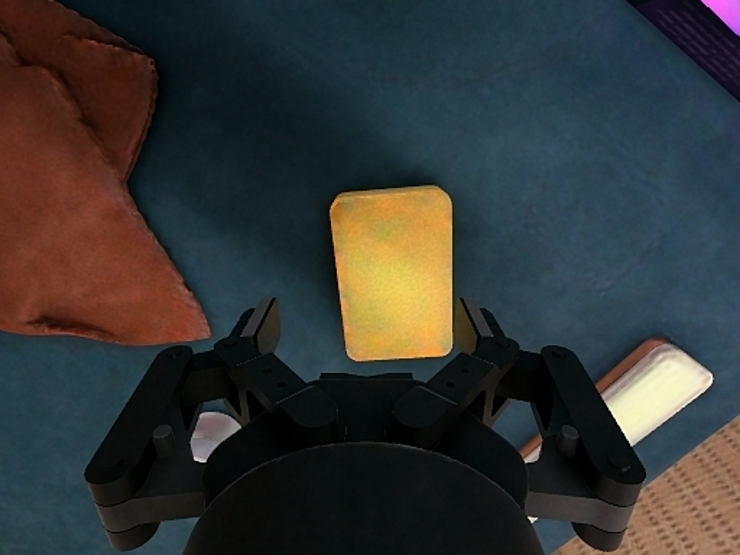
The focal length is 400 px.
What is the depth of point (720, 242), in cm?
26.4
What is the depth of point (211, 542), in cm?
6.4
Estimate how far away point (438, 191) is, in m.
0.22
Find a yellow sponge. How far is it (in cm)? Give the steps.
Position in the image: (403, 301)
Opposite edges: (389, 189), (399, 358)
Size in the image = √((399 − 389)² + (358 − 189)²) = 169 px
Real size ≈ 10.9 cm
Depth = focal length × real size ÷ size in the image = 400 × 10.9 ÷ 169 = 25.8 cm
